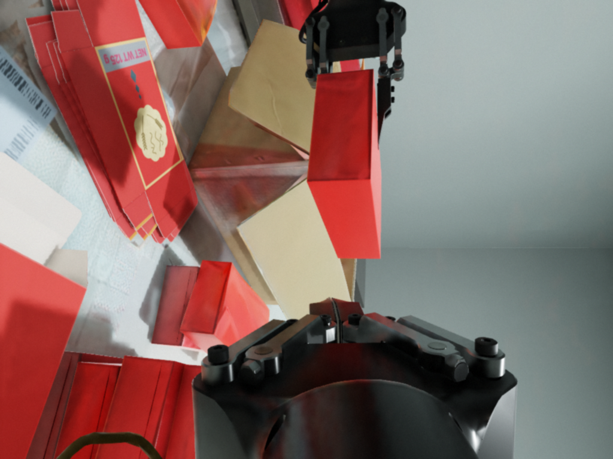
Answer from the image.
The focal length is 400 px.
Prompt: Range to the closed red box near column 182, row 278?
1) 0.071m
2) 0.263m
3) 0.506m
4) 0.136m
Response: 3) 0.506m

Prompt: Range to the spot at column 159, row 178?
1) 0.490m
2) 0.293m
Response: 1) 0.490m

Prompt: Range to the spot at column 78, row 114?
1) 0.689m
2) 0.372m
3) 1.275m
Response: 2) 0.372m

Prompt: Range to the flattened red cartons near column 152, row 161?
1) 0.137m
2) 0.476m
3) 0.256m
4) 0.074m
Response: 2) 0.476m

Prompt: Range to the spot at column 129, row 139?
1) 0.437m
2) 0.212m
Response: 1) 0.437m

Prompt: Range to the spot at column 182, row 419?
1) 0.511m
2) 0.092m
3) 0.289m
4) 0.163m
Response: 3) 0.289m

